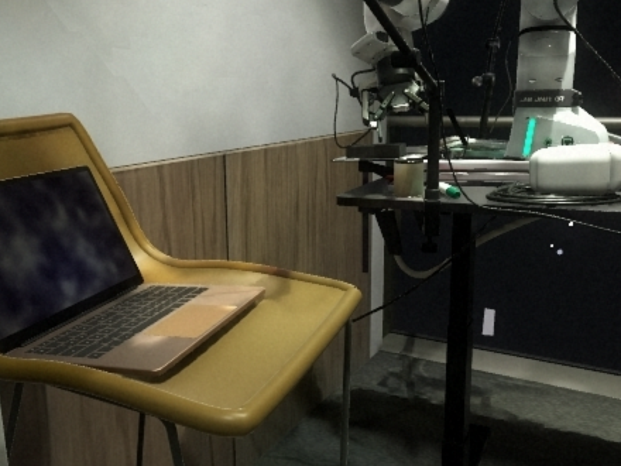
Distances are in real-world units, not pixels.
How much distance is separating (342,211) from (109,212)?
1258 millimetres

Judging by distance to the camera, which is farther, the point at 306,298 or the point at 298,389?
the point at 298,389

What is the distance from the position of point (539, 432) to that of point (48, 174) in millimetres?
1696

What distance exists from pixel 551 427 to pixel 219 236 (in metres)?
1.243

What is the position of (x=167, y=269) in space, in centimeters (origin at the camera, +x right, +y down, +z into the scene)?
(-23.9, 6.0, 105.6)

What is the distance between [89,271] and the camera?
2.974 feet

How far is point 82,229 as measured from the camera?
3.045ft

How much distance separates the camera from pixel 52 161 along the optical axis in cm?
97.1

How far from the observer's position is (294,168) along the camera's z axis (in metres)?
1.863

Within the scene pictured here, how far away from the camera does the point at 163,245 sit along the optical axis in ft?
4.544

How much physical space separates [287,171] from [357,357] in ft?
3.033

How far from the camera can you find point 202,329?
774mm

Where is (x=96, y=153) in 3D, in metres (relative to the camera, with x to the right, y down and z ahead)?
(-0.349, -0.130, 1.034)

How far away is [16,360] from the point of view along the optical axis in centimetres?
69.1

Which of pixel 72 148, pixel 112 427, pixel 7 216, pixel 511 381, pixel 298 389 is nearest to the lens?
pixel 7 216

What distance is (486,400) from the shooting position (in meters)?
2.215

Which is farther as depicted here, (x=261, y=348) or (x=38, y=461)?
(x=38, y=461)

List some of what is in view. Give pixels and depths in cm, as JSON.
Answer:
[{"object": "black cable coil", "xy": [603, 199], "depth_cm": 113.4}, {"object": "white rounded block", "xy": [596, 158], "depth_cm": 110.8}, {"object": "metal container", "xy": [407, 175], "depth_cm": 123.1}]
